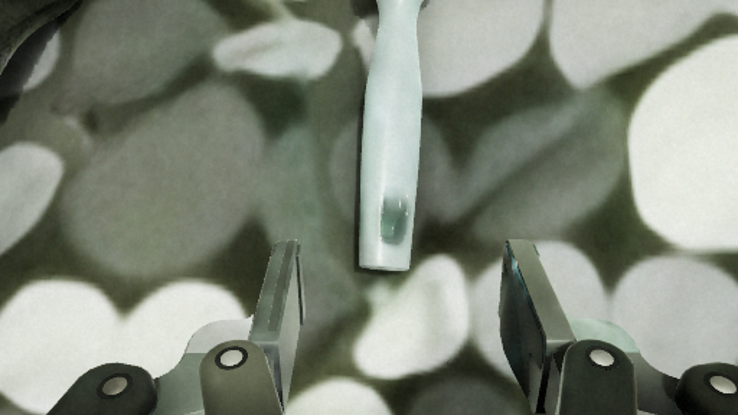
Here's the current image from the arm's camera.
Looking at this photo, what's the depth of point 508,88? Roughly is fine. 0.24 meters
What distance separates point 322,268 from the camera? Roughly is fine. 0.24 meters
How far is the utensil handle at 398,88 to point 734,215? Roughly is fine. 0.14 meters
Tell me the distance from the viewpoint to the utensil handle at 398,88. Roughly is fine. 0.22 meters
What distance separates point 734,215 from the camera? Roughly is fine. 0.22 meters
